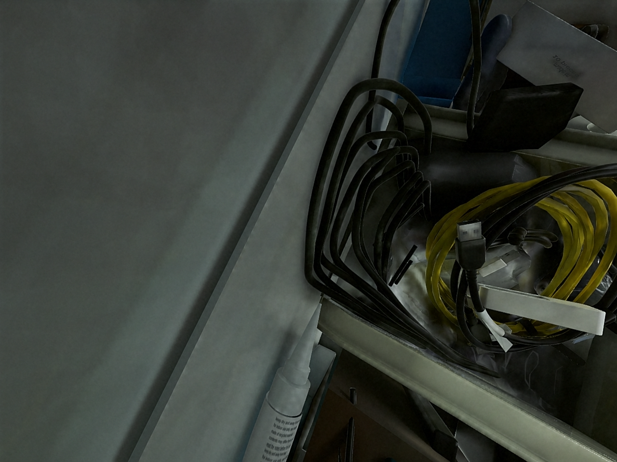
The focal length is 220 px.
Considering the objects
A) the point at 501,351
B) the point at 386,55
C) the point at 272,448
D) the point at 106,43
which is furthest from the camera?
the point at 501,351

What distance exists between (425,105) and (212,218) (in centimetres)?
20.7

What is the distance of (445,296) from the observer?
215mm

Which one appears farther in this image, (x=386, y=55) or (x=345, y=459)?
(x=386, y=55)

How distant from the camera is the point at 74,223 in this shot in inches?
1.37

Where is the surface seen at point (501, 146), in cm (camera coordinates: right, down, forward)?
(14.7, -6.5, 16.5)

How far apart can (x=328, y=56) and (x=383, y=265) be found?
0.421ft

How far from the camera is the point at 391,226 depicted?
14.5cm

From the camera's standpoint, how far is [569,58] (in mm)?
212

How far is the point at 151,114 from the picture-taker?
0.040 m

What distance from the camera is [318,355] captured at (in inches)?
9.94

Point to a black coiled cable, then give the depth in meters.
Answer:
(467, 253), 0.144 meters

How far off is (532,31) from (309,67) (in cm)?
30.1

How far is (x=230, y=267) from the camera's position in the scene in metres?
0.065

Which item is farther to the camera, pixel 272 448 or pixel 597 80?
pixel 597 80

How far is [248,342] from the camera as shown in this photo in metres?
0.091

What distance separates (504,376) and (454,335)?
55 millimetres

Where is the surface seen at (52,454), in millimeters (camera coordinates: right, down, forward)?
(-50, 44, 42)
